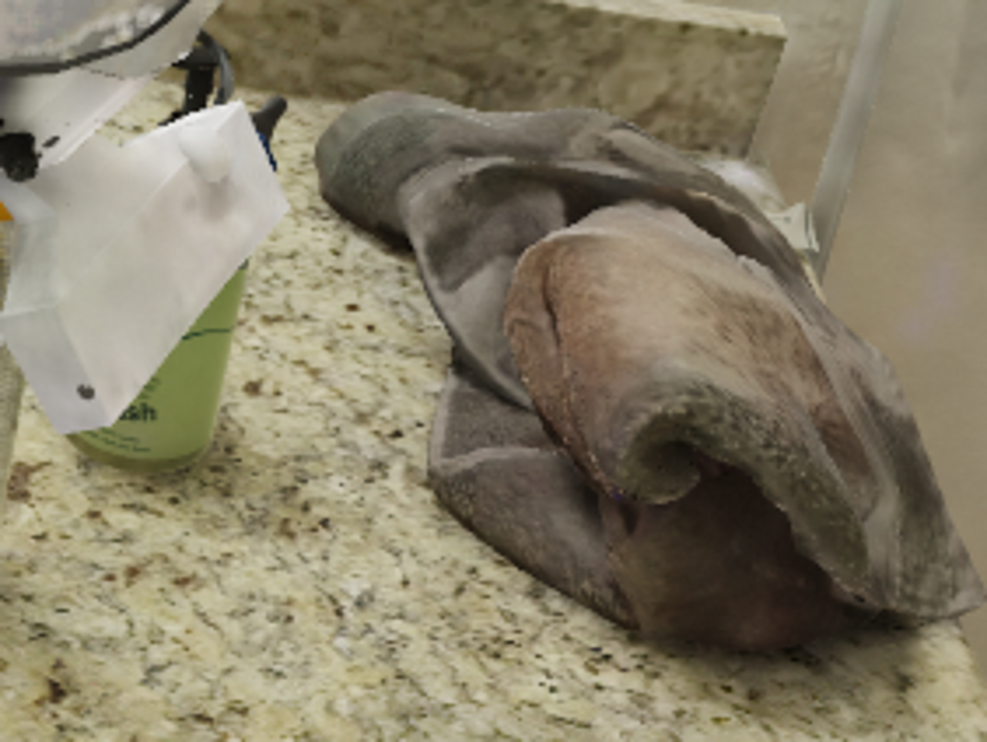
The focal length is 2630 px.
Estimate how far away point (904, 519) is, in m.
1.125
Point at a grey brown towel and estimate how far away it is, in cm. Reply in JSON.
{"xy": [719, 365], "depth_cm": 103.5}
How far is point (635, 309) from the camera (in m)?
1.062
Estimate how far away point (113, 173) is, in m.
0.731
